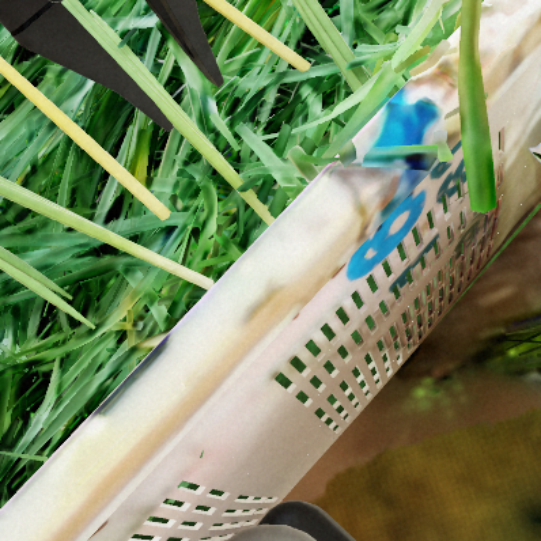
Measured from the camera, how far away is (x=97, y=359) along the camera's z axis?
447 millimetres

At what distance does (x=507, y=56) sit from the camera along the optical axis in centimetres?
29.0

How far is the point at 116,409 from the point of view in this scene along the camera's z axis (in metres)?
0.278

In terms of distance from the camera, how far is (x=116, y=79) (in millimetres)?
305

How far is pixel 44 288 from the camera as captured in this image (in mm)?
425

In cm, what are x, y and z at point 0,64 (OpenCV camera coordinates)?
(-16.1, -12.3, 48.0)

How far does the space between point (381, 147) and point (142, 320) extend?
23.7 cm

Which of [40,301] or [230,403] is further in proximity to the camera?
[40,301]

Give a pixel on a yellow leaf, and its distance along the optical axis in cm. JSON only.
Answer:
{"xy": [271, 42], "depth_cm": 43.7}

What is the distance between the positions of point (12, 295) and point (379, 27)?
25.5cm

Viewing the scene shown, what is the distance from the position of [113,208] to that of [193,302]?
0.076 m

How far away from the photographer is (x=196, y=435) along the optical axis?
1.176ft

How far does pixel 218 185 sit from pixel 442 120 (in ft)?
0.655

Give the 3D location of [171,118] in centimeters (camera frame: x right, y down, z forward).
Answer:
(-5.3, -8.2, 43.7)

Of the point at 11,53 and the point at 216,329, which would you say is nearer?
the point at 216,329

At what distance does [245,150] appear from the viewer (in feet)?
1.423

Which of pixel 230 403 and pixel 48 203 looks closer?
pixel 230 403

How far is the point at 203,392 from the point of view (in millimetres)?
288
